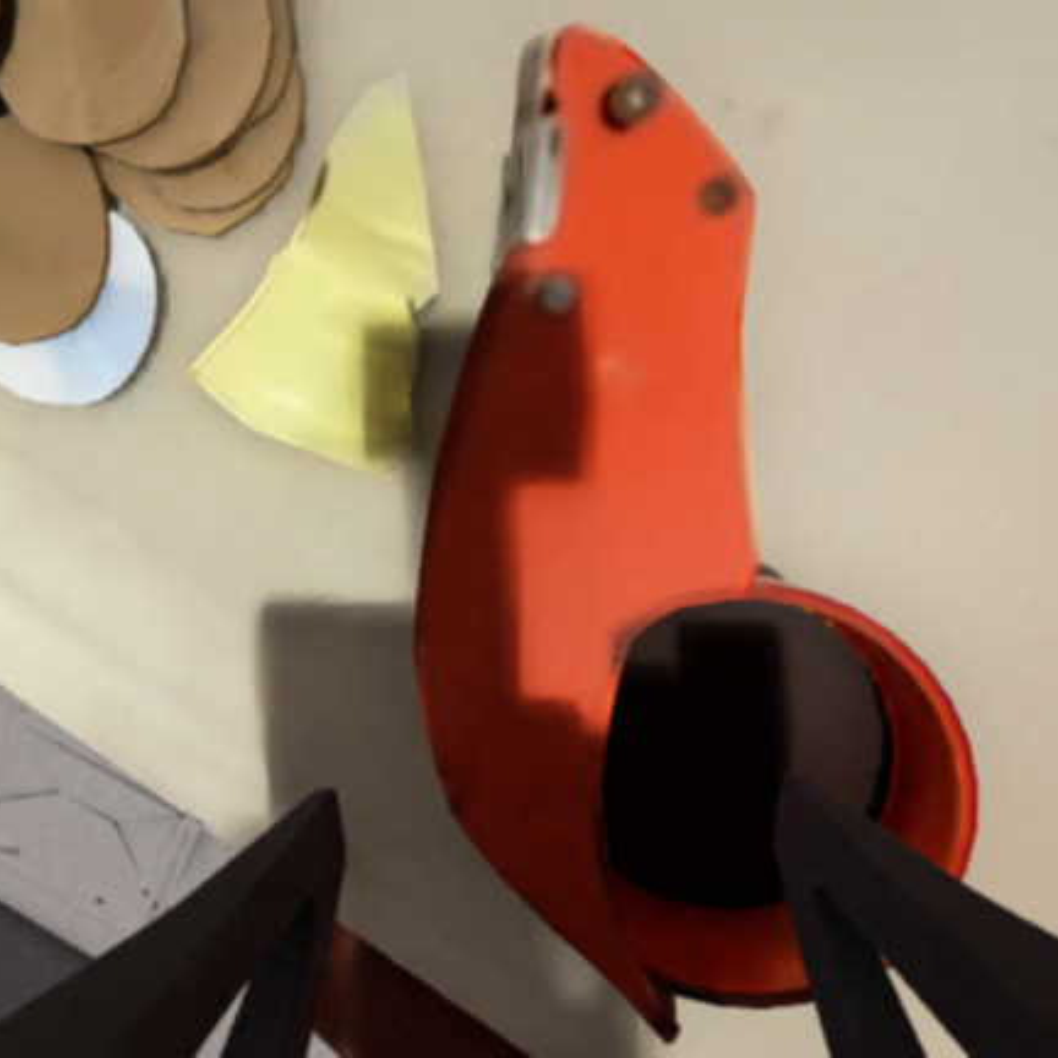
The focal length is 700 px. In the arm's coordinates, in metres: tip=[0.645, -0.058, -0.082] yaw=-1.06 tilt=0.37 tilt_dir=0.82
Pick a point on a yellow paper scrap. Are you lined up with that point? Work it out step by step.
Yellow paper scrap: pixel (348, 258)
Where the gripper would land: (561, 786)
Gap right in the image: about -0.051 m
Gap up in the image: about 0.105 m
Image right, in the arm's axes = (cos(yaw), sin(yaw)) = (cos(-1.06), sin(-1.06)) = (0.489, -0.872)
Image up, in the arm's axes = (-sin(yaw), cos(yaw)) = (0.872, 0.489)
Move = gap right * image right + gap up * image up = -0.051 * (0.489, -0.872) + 0.105 * (0.872, 0.489) = (0.067, 0.096) m
Goal = tip + move = (0.645, -0.058) + (0.067, 0.096) = (0.712, 0.038) m
Distance to move = sqrt(0.067^2 + 0.096^2) = 0.117 m
Lined up (within 0.02 m)? 0.117 >= 0.02, so no
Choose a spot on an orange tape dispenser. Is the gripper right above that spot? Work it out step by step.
Orange tape dispenser: pixel (598, 309)
Where the gripper would land: (561, 786)
Gap right in the image: about 0.009 m
Gap up in the image: about 0.079 m
Image right, in the arm's axes = (cos(yaw), sin(yaw)) = (cos(-1.06), sin(-1.06)) = (0.489, -0.872)
Image up, in the arm's axes = (-sin(yaw), cos(yaw)) = (0.872, 0.489)
Move = gap right * image right + gap up * image up = 0.009 * (0.489, -0.872) + 0.079 * (0.872, 0.489) = (0.073, 0.031) m
Goal = tip + move = (0.645, -0.058) + (0.073, 0.031) = (0.718, -0.027) m
Distance to move = sqrt(0.073^2 + 0.031^2) = 0.079 m
Lined up (within 0.02 m)? 0.079 >= 0.02, so no
